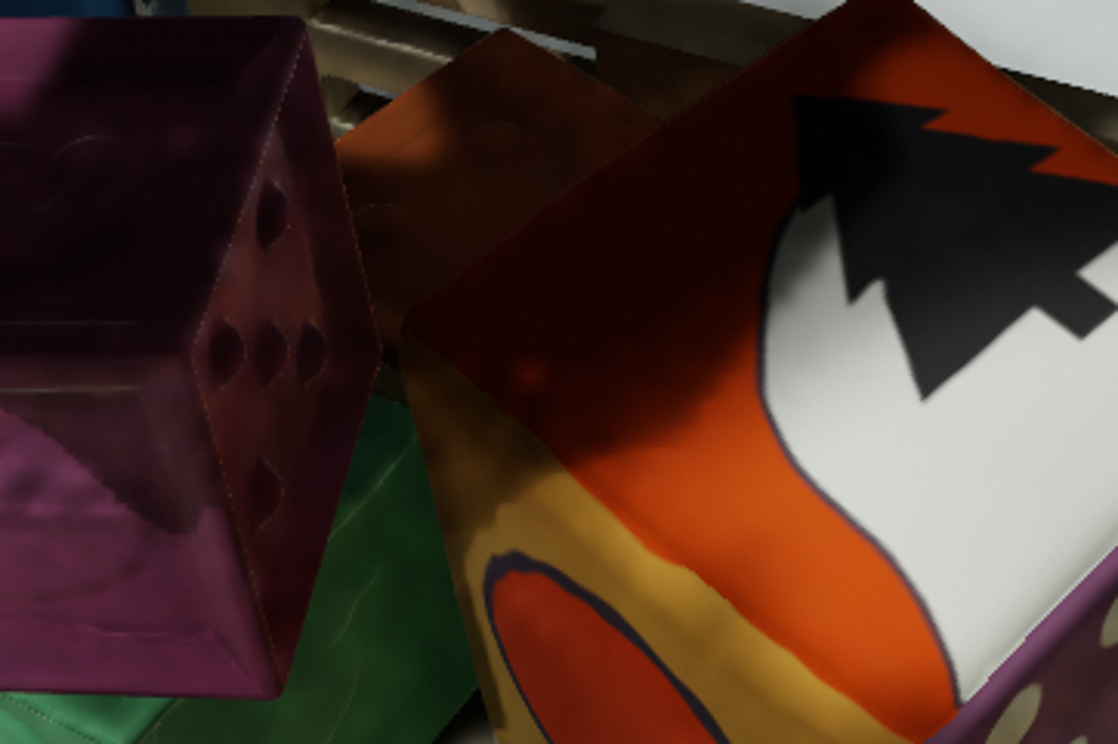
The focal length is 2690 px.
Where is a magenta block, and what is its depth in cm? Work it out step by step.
Pixel: (118, 196)
Edges: (38, 19), (38, 693)
Size in pixels = 693 - 19 = 674 px
Physical size ≈ 7.4 cm
Distance = focal length · physical size / size in pixels = 2690 · 7.4 / 674 = 29.5 cm
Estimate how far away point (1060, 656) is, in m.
0.275
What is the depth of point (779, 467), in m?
0.281
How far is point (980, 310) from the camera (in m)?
0.294
